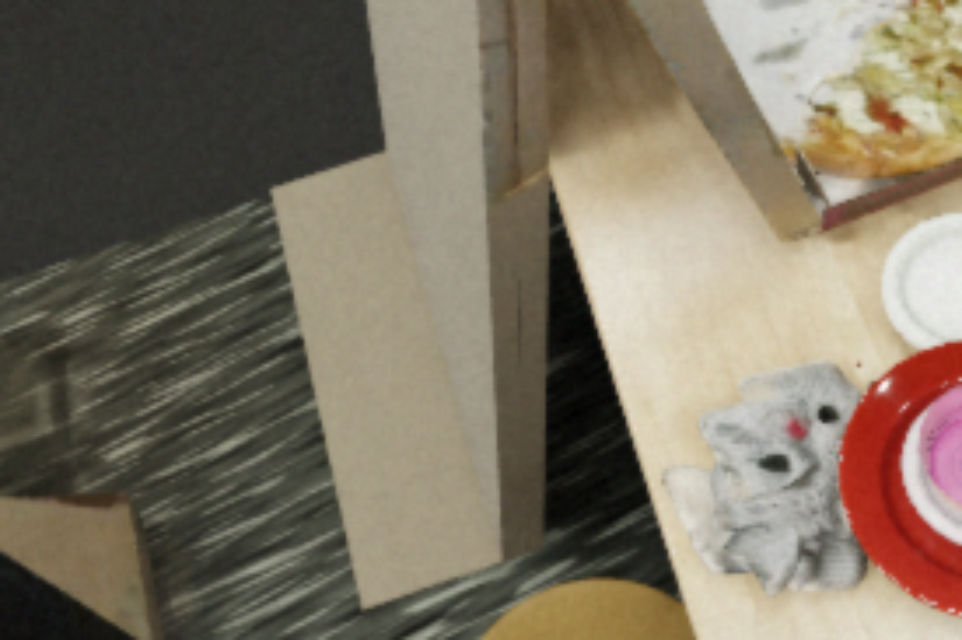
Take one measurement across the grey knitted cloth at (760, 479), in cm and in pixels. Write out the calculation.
True span ≈ 15.5 cm
Endpoints: (661, 482), (839, 478)
Apparent span = √((839 − 661)² + (482 − 478)²) = 178 px
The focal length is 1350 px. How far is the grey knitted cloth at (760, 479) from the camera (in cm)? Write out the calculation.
Depth = focal length × true span ÷ apparent span = 1350 × 15.5 ÷ 178 = 117.6 cm
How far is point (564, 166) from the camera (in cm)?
138.1
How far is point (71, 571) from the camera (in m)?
2.053
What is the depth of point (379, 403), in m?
2.347
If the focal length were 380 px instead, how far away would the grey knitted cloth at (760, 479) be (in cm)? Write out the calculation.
Depth = focal length × true span ÷ apparent span = 380 × 15.5 ÷ 178 = 33.1 cm
